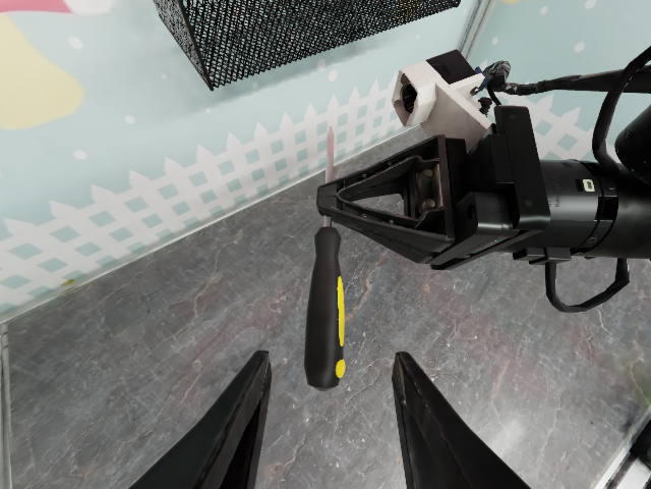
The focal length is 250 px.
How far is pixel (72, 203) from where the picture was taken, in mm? around 421 mm
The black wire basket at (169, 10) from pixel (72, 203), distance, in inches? around 14.1 in
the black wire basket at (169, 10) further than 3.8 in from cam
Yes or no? yes
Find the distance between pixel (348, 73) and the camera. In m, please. around 0.540 m
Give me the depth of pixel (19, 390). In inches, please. around 15.9 in
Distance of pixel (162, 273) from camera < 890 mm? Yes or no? yes
